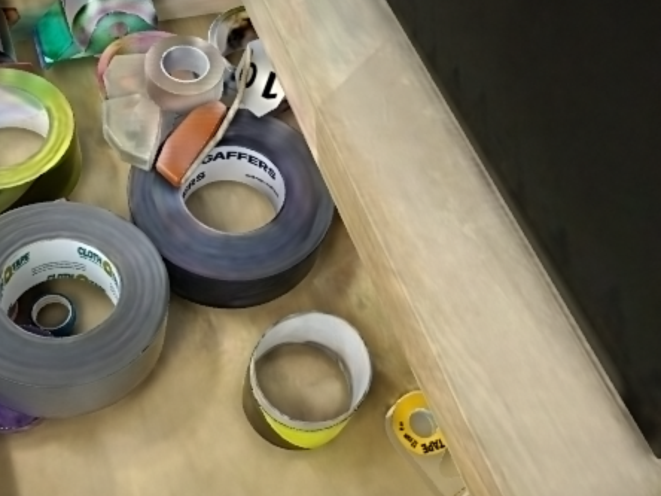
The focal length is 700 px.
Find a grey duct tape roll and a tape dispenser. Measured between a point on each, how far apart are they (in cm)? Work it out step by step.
Grey duct tape roll: at (70, 368), depth ~ 42.4 cm
Tape dispenser: at (151, 119), depth ~ 52.4 cm
Offset in the image plane ~ 17.3 cm
Depth offset = 52.4 - 42.4 = 10.0 cm
Total distance = sqrt(offset in the image plane**2 + depth offset**2) = sqrt(17.3**2 + 10.0**2) = 20.0 cm
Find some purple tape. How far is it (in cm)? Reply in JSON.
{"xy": [12, 420], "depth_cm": 45.2}
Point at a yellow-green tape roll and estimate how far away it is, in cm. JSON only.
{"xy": [42, 100], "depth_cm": 53.6}
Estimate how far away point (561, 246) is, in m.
0.383
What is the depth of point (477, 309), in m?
0.386
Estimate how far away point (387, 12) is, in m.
0.492
